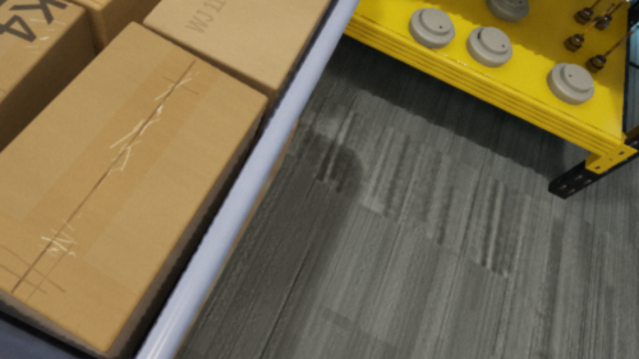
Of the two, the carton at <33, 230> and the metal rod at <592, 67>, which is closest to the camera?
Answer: The carton.
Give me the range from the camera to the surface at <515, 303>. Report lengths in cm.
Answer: Around 104.2 cm.
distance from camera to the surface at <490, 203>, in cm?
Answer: Around 114.6 cm.
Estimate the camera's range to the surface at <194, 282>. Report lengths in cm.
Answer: Around 36.6 cm.
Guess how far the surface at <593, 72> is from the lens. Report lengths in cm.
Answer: Around 110.2 cm.
